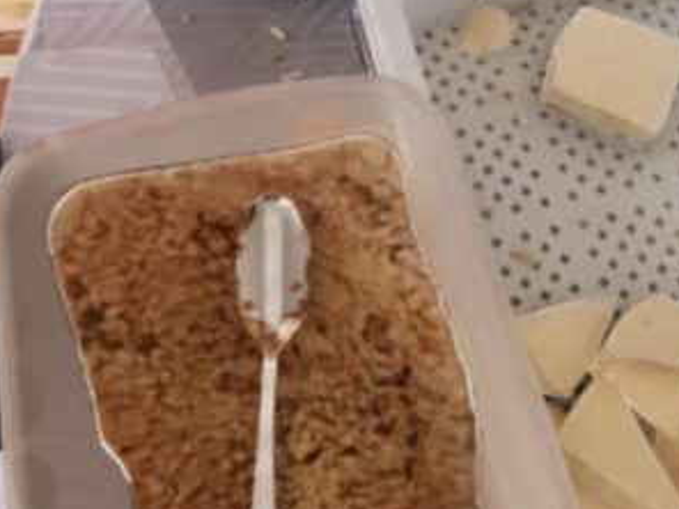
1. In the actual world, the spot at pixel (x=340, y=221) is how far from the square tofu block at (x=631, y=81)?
Roughly 15.4 cm.
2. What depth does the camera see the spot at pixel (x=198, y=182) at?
Roughly 19.4 cm.
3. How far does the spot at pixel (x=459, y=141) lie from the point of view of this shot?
Roughly 25.9 cm.
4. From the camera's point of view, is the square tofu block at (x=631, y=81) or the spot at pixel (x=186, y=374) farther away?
The square tofu block at (x=631, y=81).
